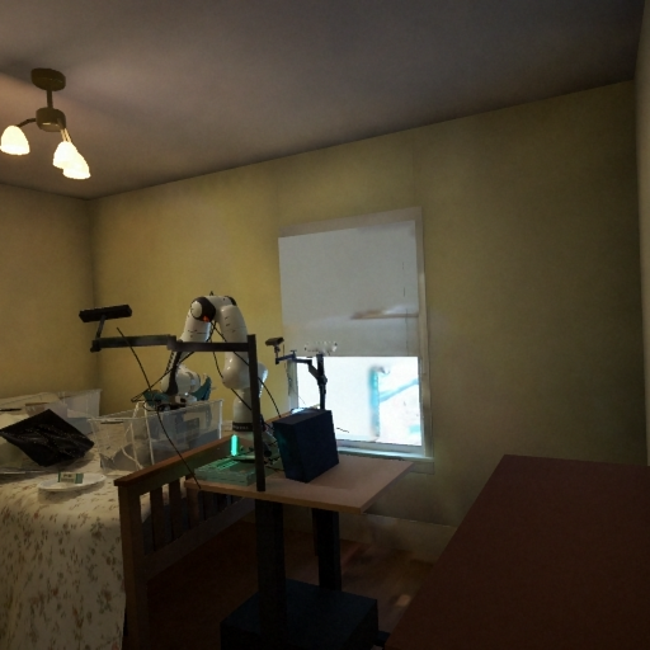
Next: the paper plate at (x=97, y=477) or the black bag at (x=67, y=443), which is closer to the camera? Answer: the paper plate
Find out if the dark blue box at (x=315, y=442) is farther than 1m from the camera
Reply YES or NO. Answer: YES
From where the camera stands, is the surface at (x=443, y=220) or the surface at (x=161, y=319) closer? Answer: the surface at (x=443, y=220)
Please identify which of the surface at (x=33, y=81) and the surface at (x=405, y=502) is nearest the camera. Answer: the surface at (x=33, y=81)
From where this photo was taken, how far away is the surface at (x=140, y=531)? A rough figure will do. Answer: 1.8m
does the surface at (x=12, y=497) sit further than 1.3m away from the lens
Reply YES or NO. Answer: YES
